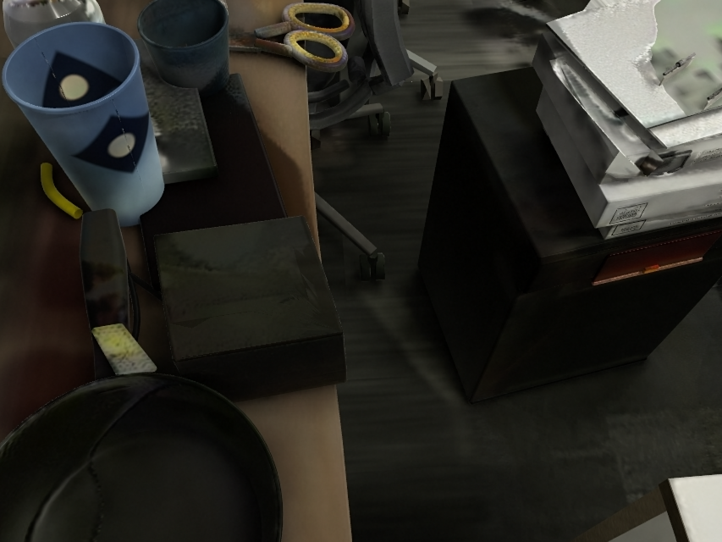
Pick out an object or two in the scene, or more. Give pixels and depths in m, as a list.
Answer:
- large black box (606, 306): 1.031 m
- scissors (289, 12): 0.646 m
- white carton (688, 193): 0.752 m
- dark blue-grey cup (180, 26): 0.583 m
- light blue cup (57, 94): 0.464 m
- yellow curved tube (46, 180): 0.529 m

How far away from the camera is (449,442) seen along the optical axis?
121.4 cm

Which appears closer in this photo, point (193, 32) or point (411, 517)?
point (193, 32)

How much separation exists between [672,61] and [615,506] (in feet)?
2.57

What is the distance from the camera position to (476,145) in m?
0.93

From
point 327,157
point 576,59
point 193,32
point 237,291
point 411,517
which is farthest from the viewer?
point 327,157

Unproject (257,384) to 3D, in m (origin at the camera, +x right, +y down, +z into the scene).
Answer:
(-0.067, 0.074, 0.422)

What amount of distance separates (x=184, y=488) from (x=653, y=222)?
66.3 centimetres

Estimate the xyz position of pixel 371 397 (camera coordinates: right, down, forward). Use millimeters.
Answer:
(20, 246, 1257)

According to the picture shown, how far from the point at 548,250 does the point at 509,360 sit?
13.49 inches

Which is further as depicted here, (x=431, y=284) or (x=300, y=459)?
(x=431, y=284)

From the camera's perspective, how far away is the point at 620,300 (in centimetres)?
102.5

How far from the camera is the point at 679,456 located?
1211 millimetres

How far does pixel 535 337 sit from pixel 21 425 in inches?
32.91

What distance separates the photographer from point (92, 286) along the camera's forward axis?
1.348 feet

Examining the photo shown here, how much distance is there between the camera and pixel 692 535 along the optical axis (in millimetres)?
331

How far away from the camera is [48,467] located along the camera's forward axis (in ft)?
1.29

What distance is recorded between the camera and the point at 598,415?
4.101 ft
